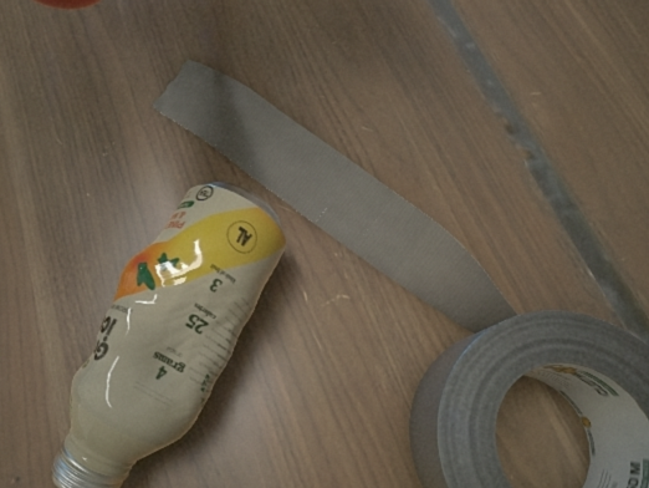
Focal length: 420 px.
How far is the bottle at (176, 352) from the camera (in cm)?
21.0
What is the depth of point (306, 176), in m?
0.29
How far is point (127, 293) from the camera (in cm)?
21.0
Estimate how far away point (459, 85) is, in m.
0.32
